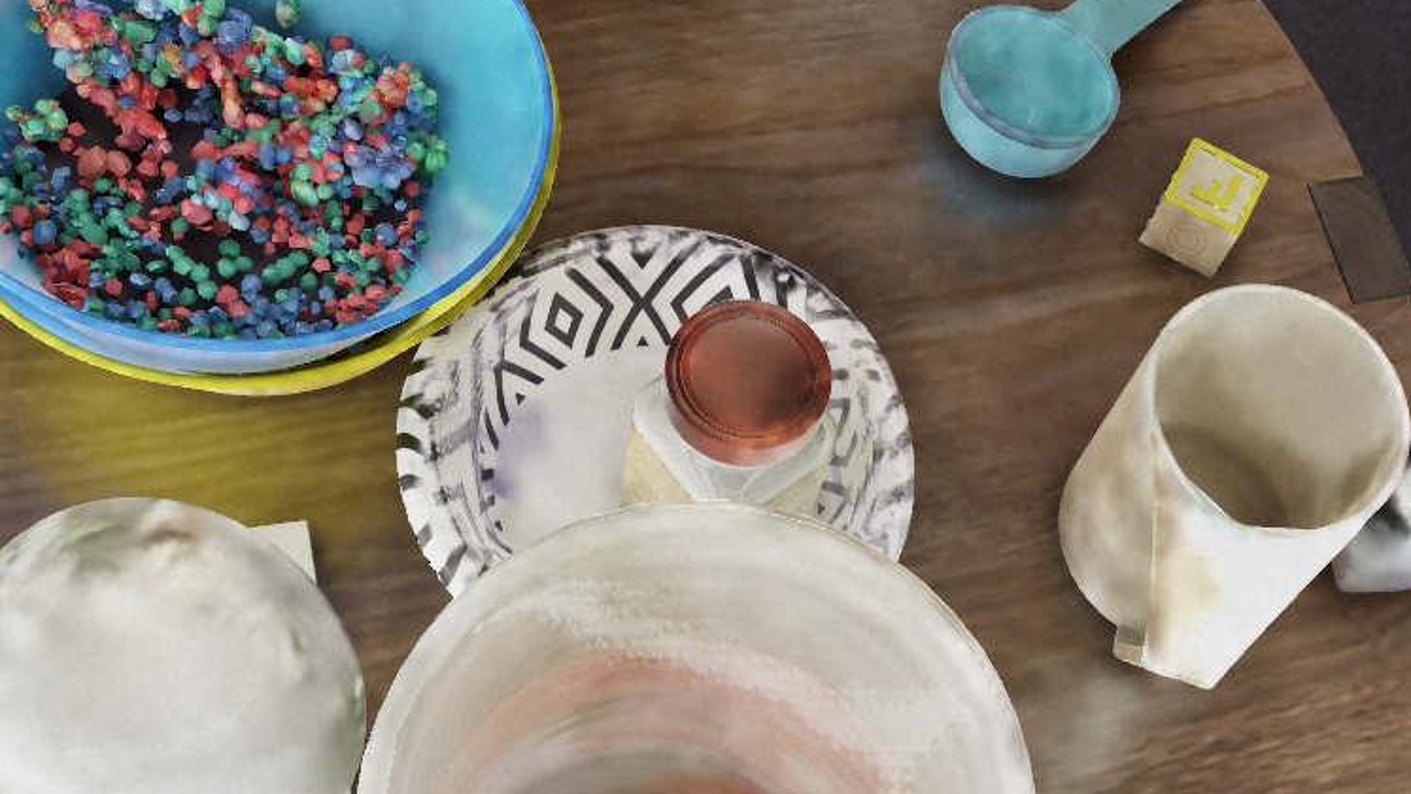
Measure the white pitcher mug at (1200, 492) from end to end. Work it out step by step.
Real size ≈ 12.0 cm
Edge pixels: (1094, 606), (1358, 325)
Apparent size = sqrt((1358 - 1094)^2 + (606 - 325)^2) = 386 px
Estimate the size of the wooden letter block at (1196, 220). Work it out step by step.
Real size ≈ 4.1 cm
Edge pixels: (1177, 260), (1230, 155)
Apparent size = sqrt((1230 - 1177)^2 + (260 - 155)^2) = 118 px
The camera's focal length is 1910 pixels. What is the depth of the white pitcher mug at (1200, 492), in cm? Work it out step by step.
Distance from the camera = focal length * real size / apparent size = 1910 * 12.0 / 386 = 59.4 cm
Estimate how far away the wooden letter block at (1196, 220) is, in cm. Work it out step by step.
Distance from the camera = focal length * real size / apparent size = 1910 * 4.1 / 118 = 66.4 cm
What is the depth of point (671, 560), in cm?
40.3
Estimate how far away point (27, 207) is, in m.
0.540
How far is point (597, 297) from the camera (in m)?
0.588
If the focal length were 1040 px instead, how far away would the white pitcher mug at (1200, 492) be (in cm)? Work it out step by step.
Distance from the camera = focal length * real size / apparent size = 1040 * 12.0 / 386 = 32.3 cm
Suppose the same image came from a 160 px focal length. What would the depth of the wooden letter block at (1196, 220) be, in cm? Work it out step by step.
Distance from the camera = focal length * real size / apparent size = 160 * 4.1 / 118 = 5.6 cm
